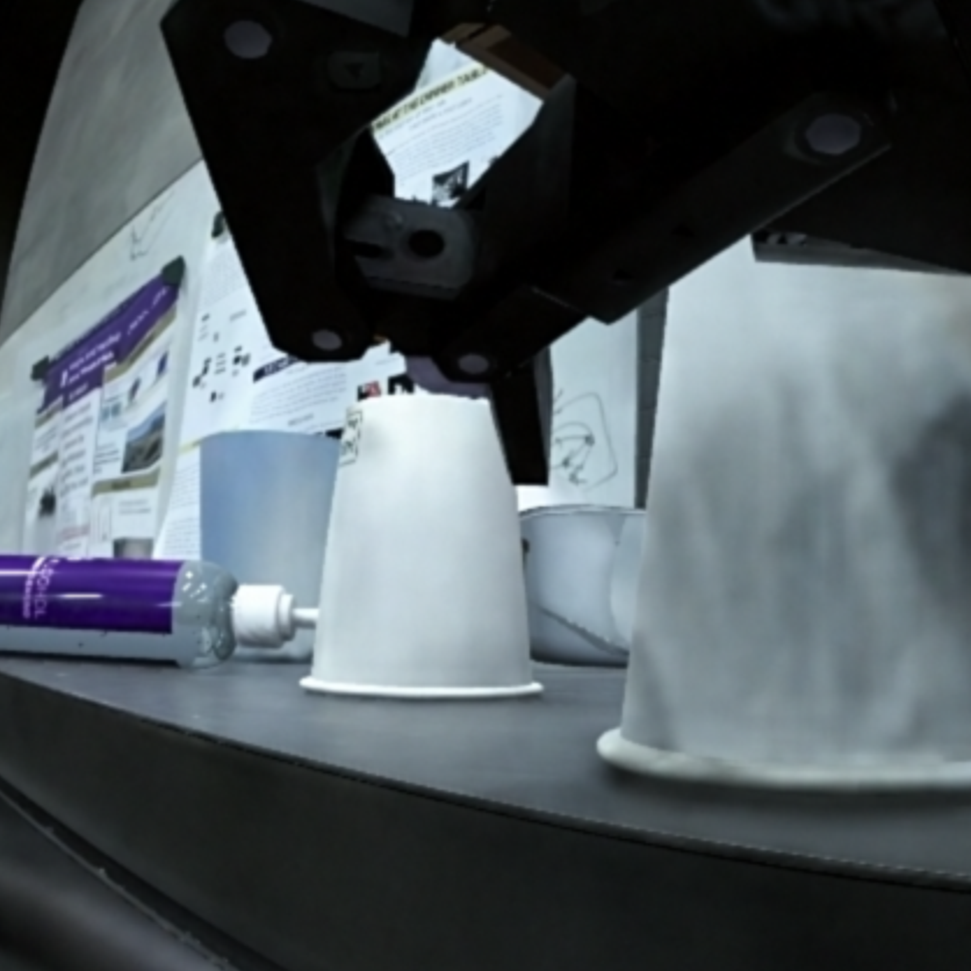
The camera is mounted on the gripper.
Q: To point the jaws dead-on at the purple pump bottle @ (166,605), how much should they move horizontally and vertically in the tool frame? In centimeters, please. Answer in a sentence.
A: In the tool frame, pointing the fingers straight at the purple pump bottle @ (166,605) calls for a shift of 21.3 cm left and 2.7 cm up.
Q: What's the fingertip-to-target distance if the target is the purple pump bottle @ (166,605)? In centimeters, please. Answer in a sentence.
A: The distance separating the purple pump bottle @ (166,605) from the fingertips is 27.4 cm.
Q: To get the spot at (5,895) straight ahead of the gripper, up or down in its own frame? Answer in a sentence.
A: In the gripper frame, pointing straight at the spot at (5,895) requires the gripper to move down.
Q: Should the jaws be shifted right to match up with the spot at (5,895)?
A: nope
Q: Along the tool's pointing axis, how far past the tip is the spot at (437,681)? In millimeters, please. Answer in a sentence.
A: Ignoring sideways offset, the spot at (437,681) is ahead of the fingertips along the tool axis by 97 mm.
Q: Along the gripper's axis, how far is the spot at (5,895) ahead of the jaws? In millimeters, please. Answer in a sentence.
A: Ignoring sideways offset, the spot at (5,895) is ahead of the fingertips along the tool axis by 114 mm.
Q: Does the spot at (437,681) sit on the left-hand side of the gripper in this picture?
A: yep
